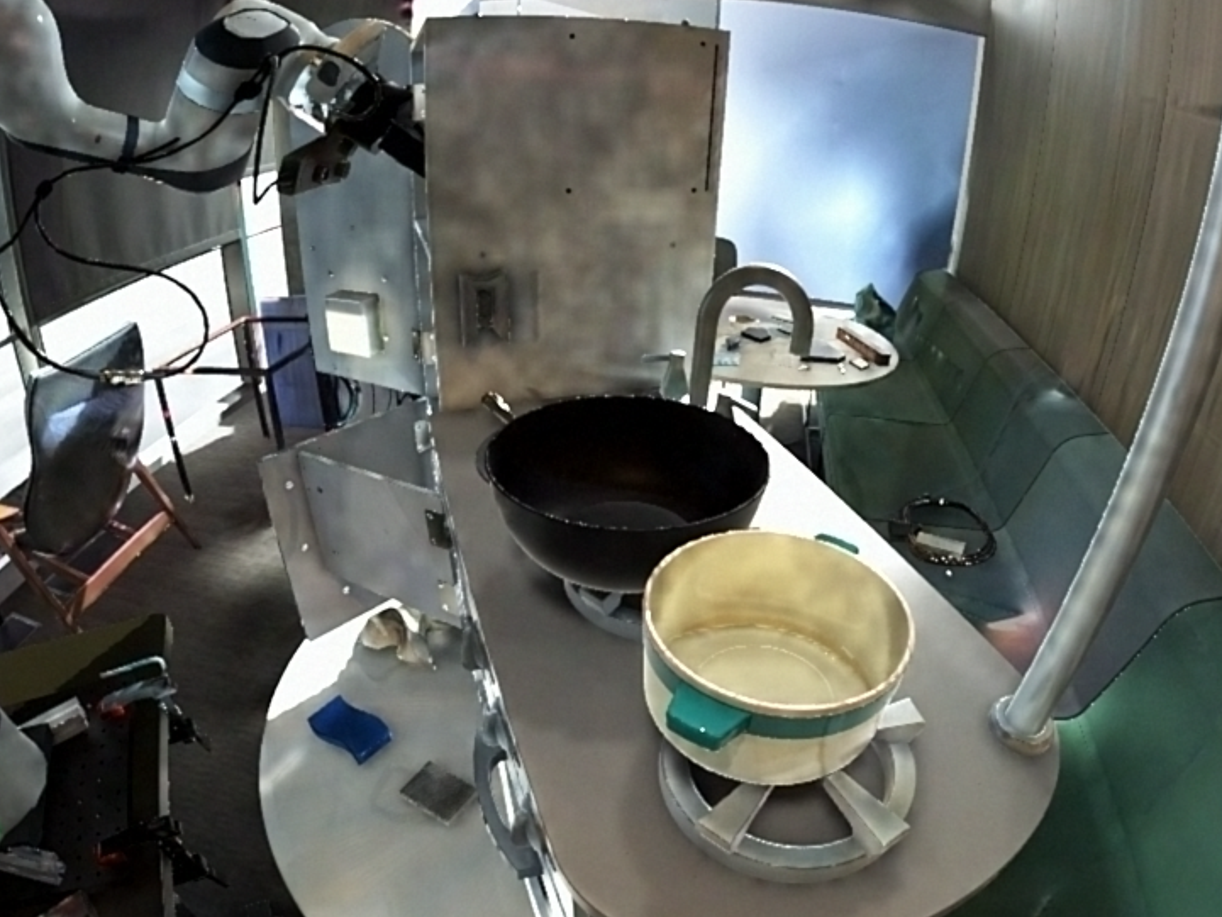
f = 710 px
Who is nearer to the camera, the lounge chair located at column 80, row 461 or the cream pot?
A: the cream pot B: the lounge chair
A
In this image, is the cream pot narrower than 70 mm?
A: No B: Yes
A
Tell me which of the black wok and the blue sponge is more distant from the lens.
A: the blue sponge B: the black wok
A
